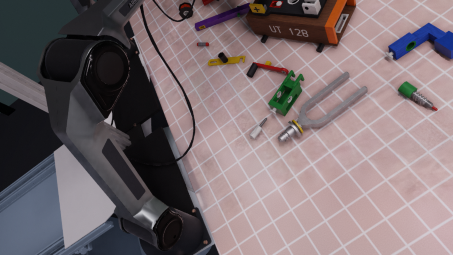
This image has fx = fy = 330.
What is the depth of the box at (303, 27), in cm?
72.6
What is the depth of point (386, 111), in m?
0.581
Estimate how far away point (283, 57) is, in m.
0.729
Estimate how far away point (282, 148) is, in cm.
63.9
